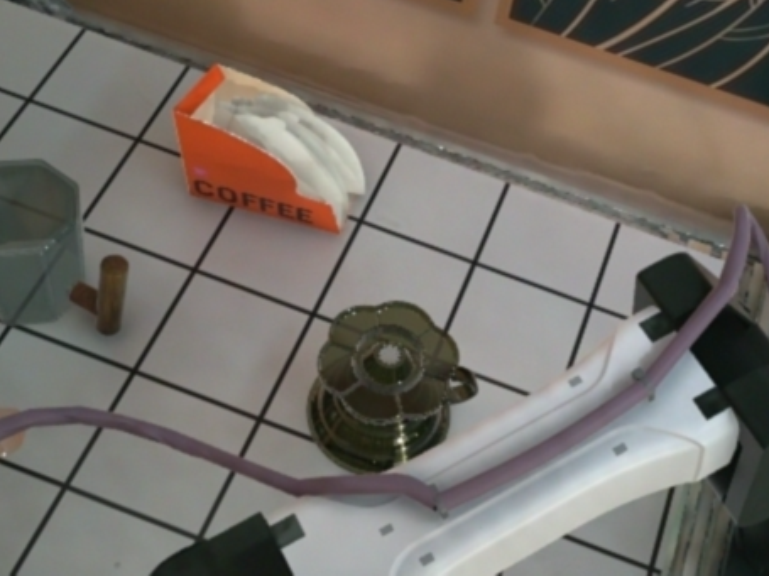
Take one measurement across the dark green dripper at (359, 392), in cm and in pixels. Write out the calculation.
Real span ≈ 12.5 cm
Opposite edges: (307, 419), (456, 345)
Span in the image = √((456 - 307)² + (419 - 345)²) = 166 px
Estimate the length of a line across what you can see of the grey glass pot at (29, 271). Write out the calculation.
Real span ≈ 12.1 cm
Opposite edges: (30, 324), (47, 164)
Span in the image = √((47 - 30)² + (324 - 164)²) = 161 px
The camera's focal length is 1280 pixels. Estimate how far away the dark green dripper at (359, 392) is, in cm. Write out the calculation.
Distance = focal length × real span / span in the image = 1280 × 12.5 / 166 = 96.4 cm
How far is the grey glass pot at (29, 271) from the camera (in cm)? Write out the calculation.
Distance = focal length × real span / span in the image = 1280 × 12.1 / 161 = 96.2 cm
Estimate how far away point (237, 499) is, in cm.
89.4
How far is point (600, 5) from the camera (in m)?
1.022
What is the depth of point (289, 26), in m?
1.154
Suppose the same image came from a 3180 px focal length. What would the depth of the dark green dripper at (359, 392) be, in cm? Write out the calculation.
Distance = focal length × real span / span in the image = 3180 × 12.5 / 166 = 239.5 cm
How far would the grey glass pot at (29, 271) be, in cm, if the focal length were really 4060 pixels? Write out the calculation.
Distance = focal length × real span / span in the image = 4060 × 12.1 / 161 = 305.1 cm
